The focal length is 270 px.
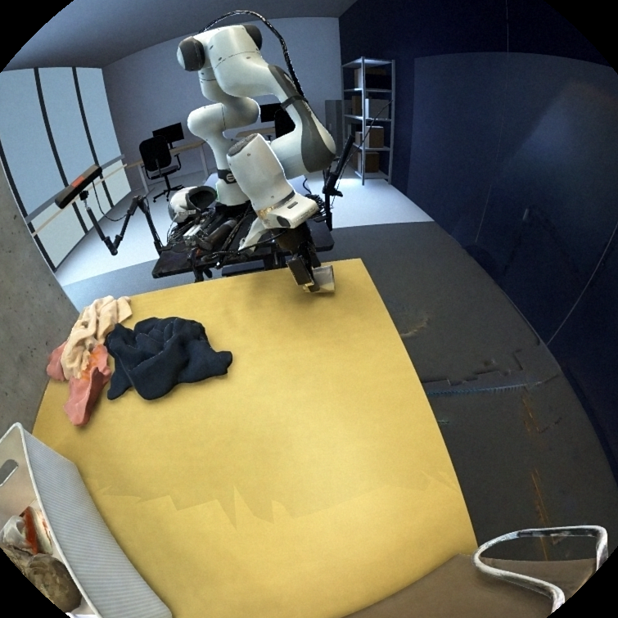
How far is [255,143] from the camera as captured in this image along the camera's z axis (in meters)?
0.394

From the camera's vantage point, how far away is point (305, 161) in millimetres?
454

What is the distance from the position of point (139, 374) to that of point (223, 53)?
0.658 m

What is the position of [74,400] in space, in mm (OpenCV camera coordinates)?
(-524, 204, 410)

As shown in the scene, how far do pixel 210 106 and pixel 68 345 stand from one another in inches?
32.86

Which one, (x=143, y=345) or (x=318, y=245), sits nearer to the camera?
(x=143, y=345)

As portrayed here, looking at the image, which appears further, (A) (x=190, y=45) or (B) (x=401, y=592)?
(A) (x=190, y=45)

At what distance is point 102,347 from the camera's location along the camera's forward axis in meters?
0.513

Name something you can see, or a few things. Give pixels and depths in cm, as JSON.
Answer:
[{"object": "headset", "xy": [178, 204], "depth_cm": 82.0}, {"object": "cream cloth", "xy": [101, 319], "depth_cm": 55.6}]

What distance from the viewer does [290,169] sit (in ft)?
1.565

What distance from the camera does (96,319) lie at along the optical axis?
551 mm

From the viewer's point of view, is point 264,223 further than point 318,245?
No

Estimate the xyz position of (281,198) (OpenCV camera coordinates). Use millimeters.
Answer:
(-49, -200, 456)

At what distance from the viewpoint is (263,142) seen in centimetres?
40.7

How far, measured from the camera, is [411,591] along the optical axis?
0.183 meters

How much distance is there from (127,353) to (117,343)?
0.101ft

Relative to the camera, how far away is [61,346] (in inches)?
20.25

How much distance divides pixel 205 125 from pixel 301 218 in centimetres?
61.7
